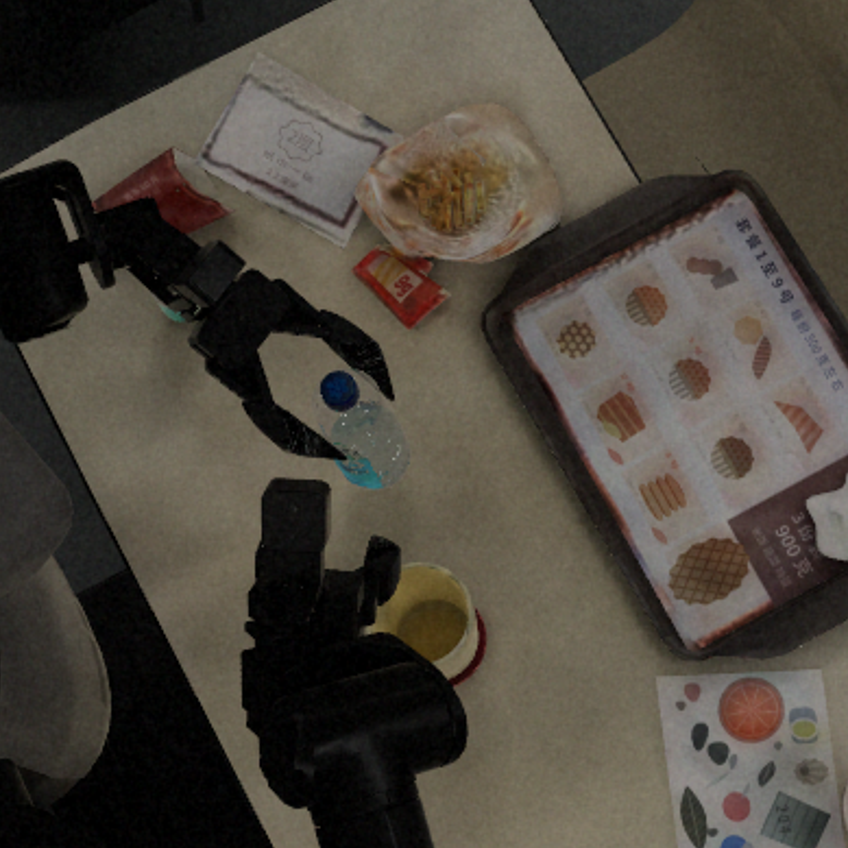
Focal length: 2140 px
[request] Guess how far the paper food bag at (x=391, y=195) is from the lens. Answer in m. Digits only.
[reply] 1.98
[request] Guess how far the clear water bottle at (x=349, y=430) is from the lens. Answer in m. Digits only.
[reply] 1.78
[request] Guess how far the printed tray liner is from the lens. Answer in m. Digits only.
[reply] 1.95
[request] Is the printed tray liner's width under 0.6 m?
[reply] yes
